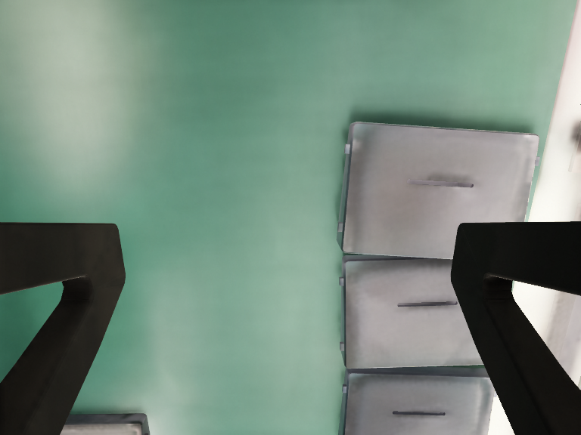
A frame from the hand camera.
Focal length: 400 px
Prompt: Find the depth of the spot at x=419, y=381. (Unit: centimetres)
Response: 21.1 centimetres

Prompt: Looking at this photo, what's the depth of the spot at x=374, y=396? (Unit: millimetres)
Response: 212 millimetres

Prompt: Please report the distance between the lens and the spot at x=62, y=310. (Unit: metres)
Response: 0.075 metres

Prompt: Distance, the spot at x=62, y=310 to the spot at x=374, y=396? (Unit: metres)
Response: 0.179 metres

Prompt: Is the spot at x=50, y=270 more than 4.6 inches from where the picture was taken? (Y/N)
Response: N

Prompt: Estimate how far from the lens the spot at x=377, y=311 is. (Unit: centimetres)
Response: 19.1 centimetres

